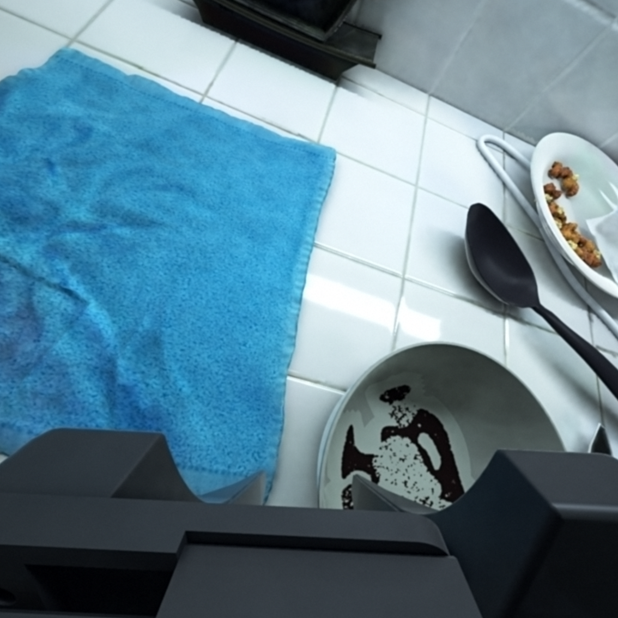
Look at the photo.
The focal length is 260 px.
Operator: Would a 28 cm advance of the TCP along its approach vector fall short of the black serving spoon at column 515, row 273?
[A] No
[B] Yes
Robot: [A] No
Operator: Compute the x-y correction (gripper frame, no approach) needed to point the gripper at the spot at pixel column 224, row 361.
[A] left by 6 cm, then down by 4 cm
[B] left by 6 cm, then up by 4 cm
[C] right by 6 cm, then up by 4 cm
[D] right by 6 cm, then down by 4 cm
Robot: [B] left by 6 cm, then up by 4 cm
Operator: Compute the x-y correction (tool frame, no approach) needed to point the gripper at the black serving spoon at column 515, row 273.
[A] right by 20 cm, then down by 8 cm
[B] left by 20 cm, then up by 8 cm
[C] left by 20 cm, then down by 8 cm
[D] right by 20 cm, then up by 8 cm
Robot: [D] right by 20 cm, then up by 8 cm
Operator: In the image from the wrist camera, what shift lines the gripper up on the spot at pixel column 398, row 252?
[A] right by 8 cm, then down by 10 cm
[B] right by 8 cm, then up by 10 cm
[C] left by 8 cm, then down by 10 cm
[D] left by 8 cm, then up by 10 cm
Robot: [B] right by 8 cm, then up by 10 cm
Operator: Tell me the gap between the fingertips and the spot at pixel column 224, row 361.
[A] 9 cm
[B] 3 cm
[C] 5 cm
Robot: [A] 9 cm
